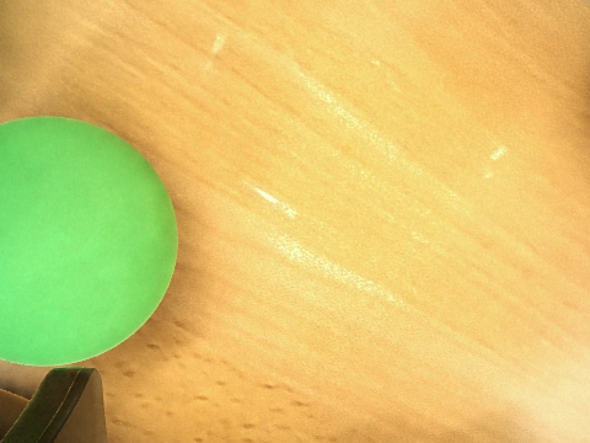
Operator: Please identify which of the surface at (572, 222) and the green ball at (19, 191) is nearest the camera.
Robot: the green ball at (19, 191)
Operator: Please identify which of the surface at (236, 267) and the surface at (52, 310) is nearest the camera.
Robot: the surface at (52, 310)
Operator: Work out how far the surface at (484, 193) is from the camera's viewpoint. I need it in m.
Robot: 0.208 metres
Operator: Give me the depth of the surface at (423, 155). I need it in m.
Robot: 0.205 metres
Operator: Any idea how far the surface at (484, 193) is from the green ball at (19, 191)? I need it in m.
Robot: 0.119 metres
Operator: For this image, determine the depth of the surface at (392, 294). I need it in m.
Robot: 0.219 metres
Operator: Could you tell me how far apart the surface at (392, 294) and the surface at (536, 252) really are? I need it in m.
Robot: 0.042 metres
